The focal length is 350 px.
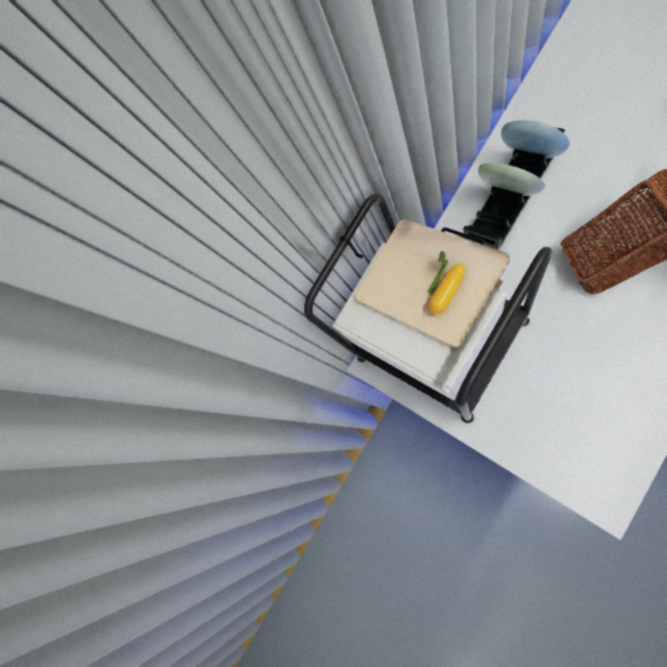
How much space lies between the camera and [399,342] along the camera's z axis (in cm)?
80.3

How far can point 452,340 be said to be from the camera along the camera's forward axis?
0.744 m

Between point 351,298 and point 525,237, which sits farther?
point 525,237

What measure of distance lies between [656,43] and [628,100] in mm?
213

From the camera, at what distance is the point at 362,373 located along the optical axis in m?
1.156

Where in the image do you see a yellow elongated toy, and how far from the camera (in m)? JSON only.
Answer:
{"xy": [447, 294], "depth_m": 0.737}

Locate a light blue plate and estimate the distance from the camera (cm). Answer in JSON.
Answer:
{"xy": [544, 144], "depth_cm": 99.1}

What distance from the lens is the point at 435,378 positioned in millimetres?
753

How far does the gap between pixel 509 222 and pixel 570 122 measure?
398 millimetres

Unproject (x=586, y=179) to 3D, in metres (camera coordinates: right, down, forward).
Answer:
(0.760, -0.462, 1.057)

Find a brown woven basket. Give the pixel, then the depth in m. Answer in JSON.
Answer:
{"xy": [612, 273], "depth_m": 0.879}

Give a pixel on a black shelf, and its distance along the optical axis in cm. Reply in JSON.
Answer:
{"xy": [489, 366], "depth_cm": 91.7}

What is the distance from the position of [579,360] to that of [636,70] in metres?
0.943

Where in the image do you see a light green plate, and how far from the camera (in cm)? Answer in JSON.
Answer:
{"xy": [497, 174], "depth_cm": 98.1}

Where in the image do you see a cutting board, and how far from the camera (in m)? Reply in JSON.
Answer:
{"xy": [418, 261], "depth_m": 0.822}

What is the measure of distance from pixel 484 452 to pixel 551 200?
0.787 m

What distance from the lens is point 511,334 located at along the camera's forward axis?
919mm

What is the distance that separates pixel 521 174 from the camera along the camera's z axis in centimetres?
94.3

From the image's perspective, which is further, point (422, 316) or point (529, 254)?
point (529, 254)

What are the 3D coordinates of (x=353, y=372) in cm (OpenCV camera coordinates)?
(6.8, 13.0, 116.8)

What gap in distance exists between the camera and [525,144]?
103.7 centimetres

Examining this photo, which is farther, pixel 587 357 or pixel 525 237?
pixel 525 237

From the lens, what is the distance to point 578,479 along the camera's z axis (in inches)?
34.19
